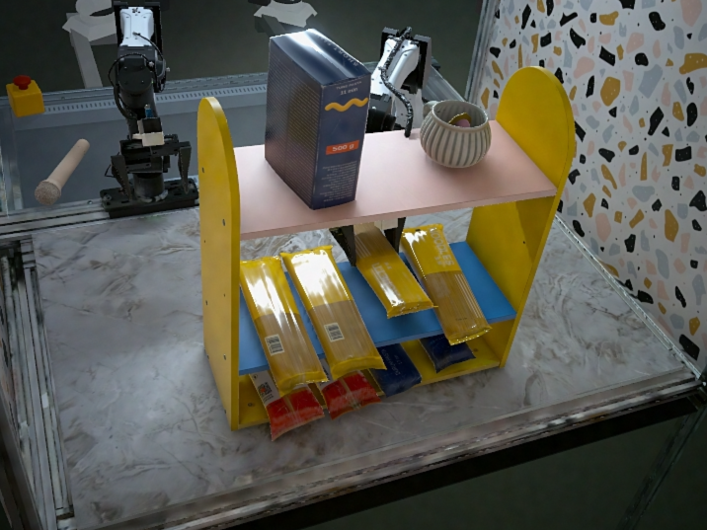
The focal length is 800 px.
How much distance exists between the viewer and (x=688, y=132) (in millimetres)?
1513

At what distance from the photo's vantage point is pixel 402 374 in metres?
1.382

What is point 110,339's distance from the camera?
4.696ft

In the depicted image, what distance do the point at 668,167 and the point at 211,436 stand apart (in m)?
1.007

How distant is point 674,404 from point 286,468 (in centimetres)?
77.4

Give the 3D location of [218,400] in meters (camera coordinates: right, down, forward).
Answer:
(-0.226, 0.227, 1.350)

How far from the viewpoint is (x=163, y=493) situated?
1.206 meters

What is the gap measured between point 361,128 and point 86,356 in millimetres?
679

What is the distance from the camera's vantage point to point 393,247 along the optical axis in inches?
55.39

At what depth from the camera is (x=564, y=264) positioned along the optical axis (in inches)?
67.46

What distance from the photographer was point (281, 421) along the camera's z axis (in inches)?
50.95

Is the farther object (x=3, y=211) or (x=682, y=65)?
(x=3, y=211)

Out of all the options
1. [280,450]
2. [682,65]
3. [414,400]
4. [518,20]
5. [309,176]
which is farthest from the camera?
[518,20]

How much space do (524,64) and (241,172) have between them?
1.070 metres

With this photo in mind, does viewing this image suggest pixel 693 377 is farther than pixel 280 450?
Yes

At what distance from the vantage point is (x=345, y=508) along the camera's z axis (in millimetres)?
1298

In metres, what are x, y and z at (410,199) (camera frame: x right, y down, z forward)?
(0.081, -0.092, 1.140)
